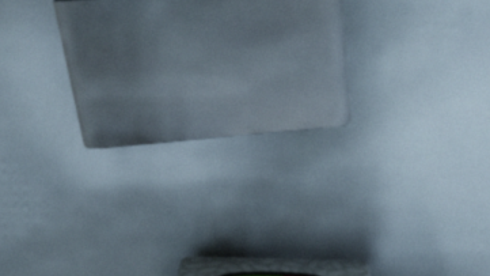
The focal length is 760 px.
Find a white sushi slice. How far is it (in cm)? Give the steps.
Pixel: (245, 21)
Opposite edges: (64, 55), (344, 29)
Apparent size = sqrt((344 - 64)^2 + (55 - 29)^2) = 281 px
Real size ≈ 3.6 cm
Distance = focal length * real size / apparent size = 760 * 3.6 / 281 = 9.7 cm
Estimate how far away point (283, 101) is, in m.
0.101
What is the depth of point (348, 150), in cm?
14.3
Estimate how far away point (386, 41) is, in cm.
13.5
